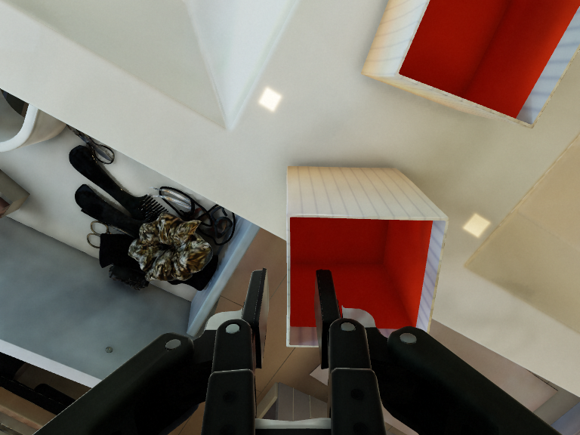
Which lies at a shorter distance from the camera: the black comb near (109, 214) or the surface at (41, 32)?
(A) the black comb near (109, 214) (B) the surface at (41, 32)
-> B
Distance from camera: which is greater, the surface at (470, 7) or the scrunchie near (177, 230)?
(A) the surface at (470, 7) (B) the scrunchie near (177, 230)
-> B
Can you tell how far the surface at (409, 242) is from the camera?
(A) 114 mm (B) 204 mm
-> B
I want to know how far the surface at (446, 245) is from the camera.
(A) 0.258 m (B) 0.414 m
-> A
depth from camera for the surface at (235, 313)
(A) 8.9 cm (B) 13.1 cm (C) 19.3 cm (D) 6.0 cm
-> B
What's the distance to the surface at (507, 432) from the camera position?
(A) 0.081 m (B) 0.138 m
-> A
